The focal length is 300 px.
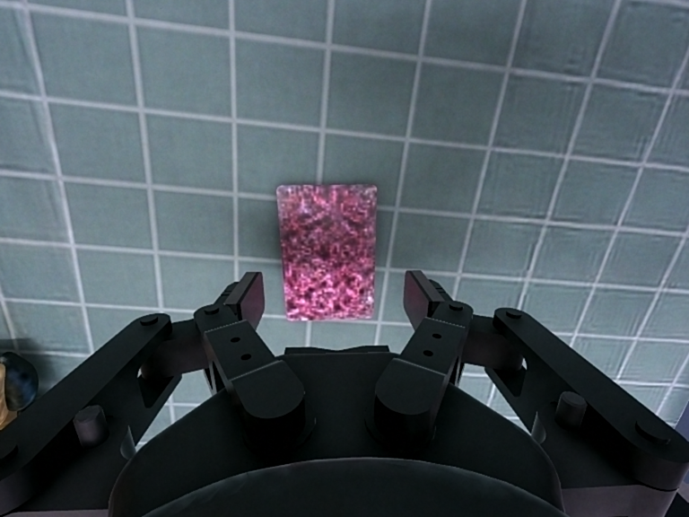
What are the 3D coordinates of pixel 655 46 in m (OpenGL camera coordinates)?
(0.163, 0.111, -0.158)

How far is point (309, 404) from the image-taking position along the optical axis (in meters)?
0.069

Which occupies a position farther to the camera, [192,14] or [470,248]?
[470,248]

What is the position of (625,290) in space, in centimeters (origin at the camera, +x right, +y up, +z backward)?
(19.1, -2.2, -20.5)

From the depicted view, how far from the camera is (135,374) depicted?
84 millimetres

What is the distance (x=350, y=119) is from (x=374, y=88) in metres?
0.020

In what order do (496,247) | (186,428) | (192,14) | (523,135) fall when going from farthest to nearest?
(496,247), (523,135), (192,14), (186,428)

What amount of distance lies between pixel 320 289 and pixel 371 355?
10.9cm

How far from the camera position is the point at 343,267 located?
0.187 metres

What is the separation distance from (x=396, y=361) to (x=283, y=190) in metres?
0.127

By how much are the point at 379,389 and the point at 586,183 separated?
195 millimetres

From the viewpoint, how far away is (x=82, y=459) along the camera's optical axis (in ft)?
0.207

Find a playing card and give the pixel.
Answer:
(345, 241)

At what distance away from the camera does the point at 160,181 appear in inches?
6.64

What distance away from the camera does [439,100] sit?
16.2 cm

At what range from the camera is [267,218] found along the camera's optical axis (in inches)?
7.01

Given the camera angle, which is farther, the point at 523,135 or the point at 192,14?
the point at 523,135

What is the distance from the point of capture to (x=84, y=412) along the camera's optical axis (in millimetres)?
65
